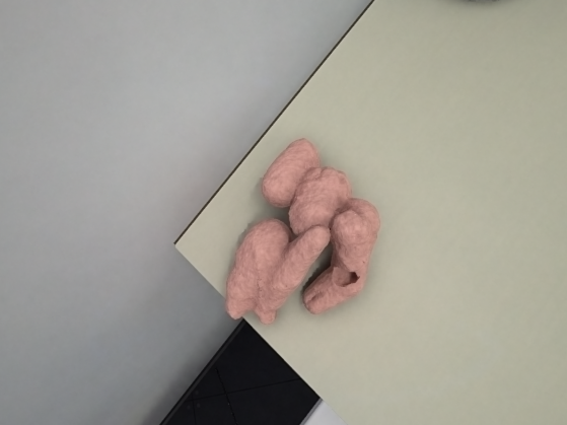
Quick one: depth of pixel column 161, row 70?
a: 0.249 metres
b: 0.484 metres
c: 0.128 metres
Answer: c
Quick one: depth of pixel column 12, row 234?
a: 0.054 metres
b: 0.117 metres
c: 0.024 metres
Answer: b
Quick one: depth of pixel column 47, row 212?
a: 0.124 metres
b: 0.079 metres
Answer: a
